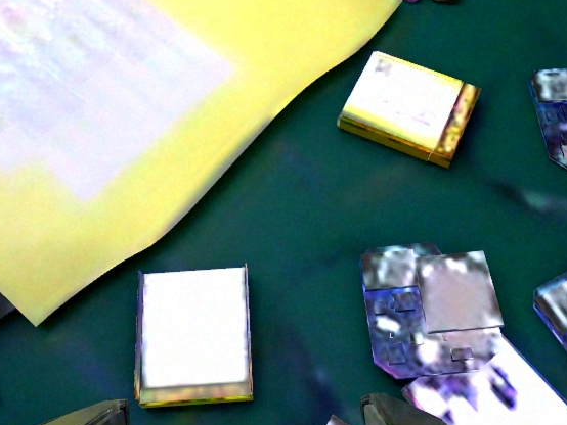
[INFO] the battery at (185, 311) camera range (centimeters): 15.1
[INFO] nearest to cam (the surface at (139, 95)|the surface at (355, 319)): surface at (355, 319)
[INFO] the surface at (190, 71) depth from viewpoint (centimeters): 18.9
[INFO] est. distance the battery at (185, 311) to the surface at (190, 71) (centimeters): 7.8
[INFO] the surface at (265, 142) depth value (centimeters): 17.9
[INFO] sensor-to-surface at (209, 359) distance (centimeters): 14.5
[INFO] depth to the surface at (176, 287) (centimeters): 15.4
